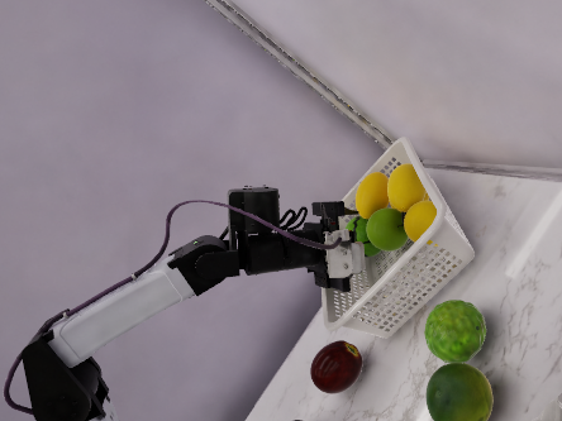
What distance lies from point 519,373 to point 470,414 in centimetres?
7.6

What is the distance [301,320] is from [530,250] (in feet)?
2.000

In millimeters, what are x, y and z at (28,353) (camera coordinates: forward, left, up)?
(641, 300, -175)

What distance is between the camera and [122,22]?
0.951 m

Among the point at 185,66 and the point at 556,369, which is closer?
the point at 556,369

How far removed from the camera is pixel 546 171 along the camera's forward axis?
2.157 feet

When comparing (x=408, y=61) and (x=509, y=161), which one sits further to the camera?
(x=509, y=161)

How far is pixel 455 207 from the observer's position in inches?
31.29

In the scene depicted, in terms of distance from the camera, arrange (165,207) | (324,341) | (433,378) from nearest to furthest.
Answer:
(433,378)
(324,341)
(165,207)

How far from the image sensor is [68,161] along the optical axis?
38.03 inches

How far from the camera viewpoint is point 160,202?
3.291 feet

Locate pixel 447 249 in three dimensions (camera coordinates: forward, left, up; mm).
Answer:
(641, -228, -54)

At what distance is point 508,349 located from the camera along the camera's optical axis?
0.518 meters

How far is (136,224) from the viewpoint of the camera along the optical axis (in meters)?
1.000

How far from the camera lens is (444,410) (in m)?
0.473

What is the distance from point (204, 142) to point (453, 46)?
572mm

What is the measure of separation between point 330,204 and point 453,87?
0.772 ft
